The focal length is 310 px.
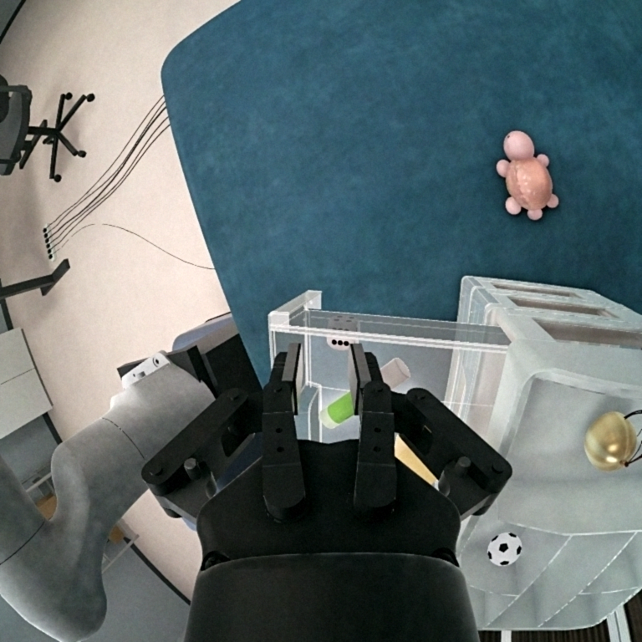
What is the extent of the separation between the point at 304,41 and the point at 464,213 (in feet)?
0.88

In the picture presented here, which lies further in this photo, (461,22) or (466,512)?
(461,22)

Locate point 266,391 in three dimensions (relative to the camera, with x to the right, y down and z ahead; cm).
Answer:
(-2.4, 3.1, 13.3)

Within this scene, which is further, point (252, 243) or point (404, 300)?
point (252, 243)

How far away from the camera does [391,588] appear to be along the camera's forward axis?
0.04 meters

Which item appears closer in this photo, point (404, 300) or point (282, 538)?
point (282, 538)

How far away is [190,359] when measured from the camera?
1.336 ft

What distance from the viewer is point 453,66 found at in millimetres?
228

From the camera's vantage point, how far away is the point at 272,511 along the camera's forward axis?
78 mm

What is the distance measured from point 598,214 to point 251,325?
1.393 ft

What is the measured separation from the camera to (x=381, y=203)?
297 millimetres

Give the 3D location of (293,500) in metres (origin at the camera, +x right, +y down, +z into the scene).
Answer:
(-0.008, 0.050, 0.078)

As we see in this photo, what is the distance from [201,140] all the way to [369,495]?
41.2 cm

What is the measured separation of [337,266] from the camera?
33.0 cm

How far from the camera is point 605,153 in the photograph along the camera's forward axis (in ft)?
0.65

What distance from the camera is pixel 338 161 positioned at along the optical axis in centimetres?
29.7

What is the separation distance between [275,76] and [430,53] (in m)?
0.18
